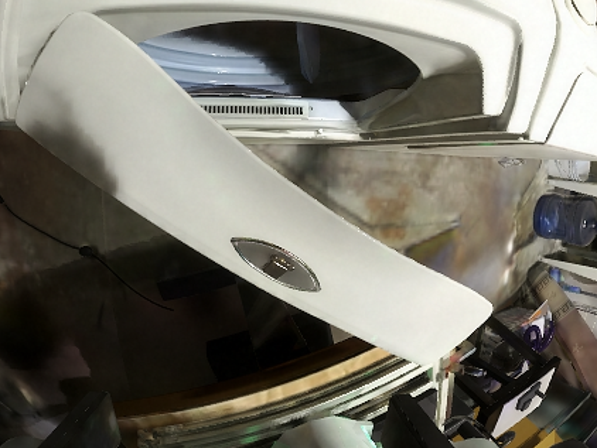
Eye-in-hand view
| the blue water jug near x=573, y=218 depth from viewpoint | 133.3 centimeters |
| estimated depth of the white washing machine near x=589, y=122 | 38.8 centimeters |
| the dryer door near x=259, y=238 range from camera | 25.7 centimeters |
| the dryer door near x=259, y=238 / the white washing machine near x=589, y=122 distance | 59.8 centimeters |
| pixel x=228, y=116 depth from viewpoint | 60.5 centimeters |
